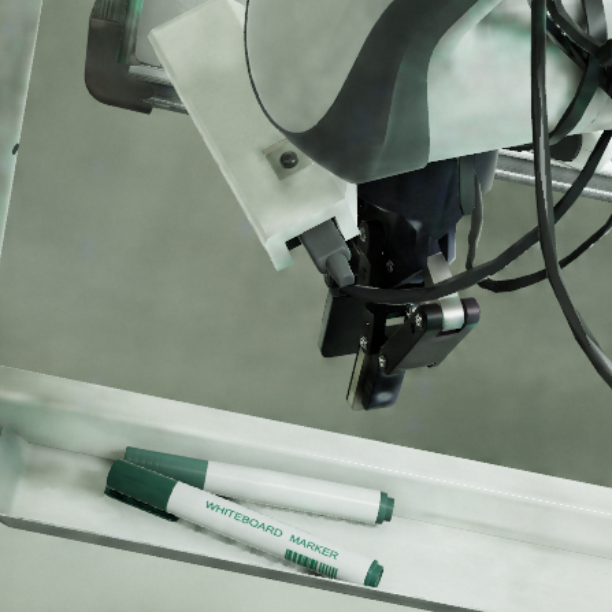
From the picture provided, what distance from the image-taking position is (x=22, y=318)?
1.87m

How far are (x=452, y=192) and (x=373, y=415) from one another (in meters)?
0.65

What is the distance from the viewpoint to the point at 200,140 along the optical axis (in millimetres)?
1787

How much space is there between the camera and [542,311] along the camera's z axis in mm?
1835

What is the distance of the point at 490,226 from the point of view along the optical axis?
5.922ft

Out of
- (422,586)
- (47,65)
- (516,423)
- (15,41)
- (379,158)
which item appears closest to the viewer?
(379,158)

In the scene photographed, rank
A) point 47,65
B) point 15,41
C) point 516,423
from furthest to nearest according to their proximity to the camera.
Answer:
point 516,423, point 47,65, point 15,41

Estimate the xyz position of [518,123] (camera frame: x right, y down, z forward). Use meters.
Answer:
(0.075, -0.065, 1.089)

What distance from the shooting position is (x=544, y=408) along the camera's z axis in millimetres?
1874

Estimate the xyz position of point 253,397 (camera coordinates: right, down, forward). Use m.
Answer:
(-0.032, 0.056, 1.886)

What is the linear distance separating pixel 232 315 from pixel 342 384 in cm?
8.2

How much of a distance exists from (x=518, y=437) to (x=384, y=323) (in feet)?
1.93

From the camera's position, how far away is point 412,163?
42.62 inches

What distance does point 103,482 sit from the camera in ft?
5.00

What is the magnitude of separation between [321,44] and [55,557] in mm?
963

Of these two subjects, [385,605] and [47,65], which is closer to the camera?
[47,65]

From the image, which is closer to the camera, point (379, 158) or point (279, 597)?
point (379, 158)

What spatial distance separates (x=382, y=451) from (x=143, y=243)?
0.33 meters

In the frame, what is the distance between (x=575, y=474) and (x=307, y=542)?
1.461ft

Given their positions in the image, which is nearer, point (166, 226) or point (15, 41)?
point (15, 41)

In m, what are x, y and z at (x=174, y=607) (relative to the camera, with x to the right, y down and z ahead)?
(-0.085, 0.195, 1.983)

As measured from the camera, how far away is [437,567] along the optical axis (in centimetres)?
152.0

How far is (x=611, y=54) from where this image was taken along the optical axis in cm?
106.1
